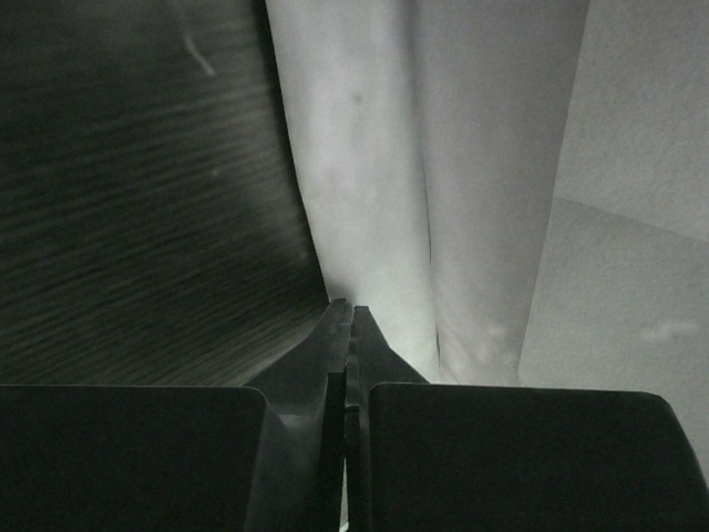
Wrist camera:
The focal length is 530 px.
The estimated depth of pixel column 401, row 27 from the camera is 10.6 cm.
The estimated depth of pixel column 72, row 92 from the camera is 7.7 cm.
The estimated depth of pixel column 300, row 428 from the camera is 5.8 cm.
The estimated depth of pixel column 219, row 58 from the camera is 9.1 cm.
The estimated depth of pixel column 369, row 345 from the camera is 11.1 cm.
The estimated depth of pixel column 125, row 379 from the camera is 11.4 cm.
The distance between the lens and pixel column 696, row 401 is 10.3 cm.
From pixel column 72, row 92 to pixel column 696, row 401 it is 12.3 cm.
